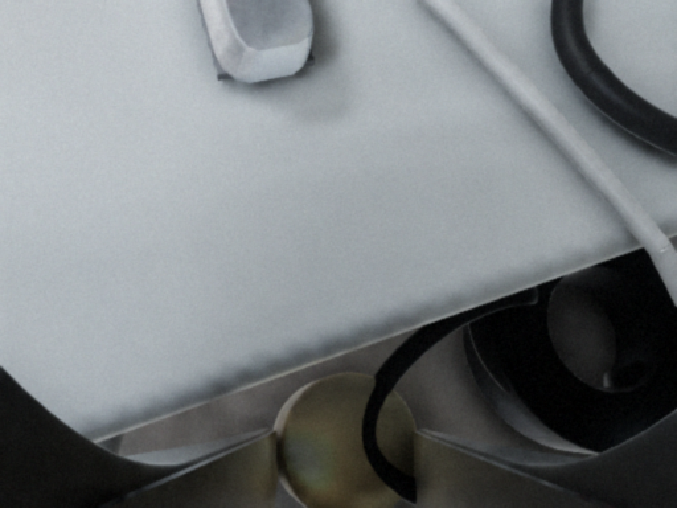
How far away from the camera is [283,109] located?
91 millimetres

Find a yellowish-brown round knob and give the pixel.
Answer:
[321, 423]

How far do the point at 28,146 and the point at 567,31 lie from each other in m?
0.096

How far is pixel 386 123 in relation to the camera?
0.094 meters

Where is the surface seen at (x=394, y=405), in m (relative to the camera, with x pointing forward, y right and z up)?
(0.115, 0.012, -0.033)

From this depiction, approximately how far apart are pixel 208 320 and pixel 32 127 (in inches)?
1.61

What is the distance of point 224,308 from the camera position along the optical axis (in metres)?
0.079

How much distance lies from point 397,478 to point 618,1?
0.109 m

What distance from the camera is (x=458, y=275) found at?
0.087 meters

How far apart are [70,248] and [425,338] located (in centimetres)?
7.5

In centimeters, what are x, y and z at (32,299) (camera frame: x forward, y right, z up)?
(7.5, -4.3, -0.6)

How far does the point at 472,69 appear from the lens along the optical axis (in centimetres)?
10.0

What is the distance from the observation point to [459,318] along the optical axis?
0.123 m

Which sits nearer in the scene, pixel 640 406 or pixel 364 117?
pixel 364 117

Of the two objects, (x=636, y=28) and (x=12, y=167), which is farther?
(x=636, y=28)

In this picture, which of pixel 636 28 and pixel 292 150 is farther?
pixel 636 28

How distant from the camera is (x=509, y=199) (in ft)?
0.306

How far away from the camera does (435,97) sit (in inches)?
3.81
